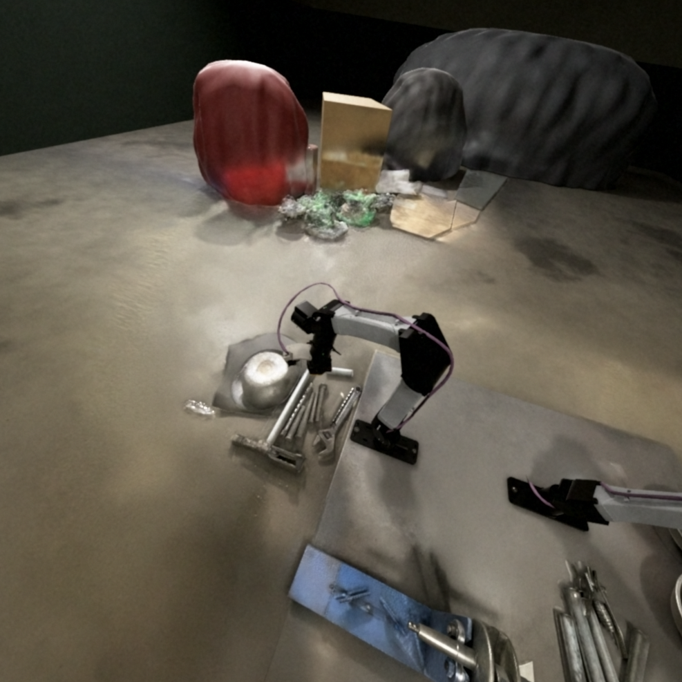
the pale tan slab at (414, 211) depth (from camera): 76.5 in.
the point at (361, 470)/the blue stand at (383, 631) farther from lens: The point at (361, 470).
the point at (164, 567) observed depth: 22.6 in.
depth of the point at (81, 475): 26.3 in.
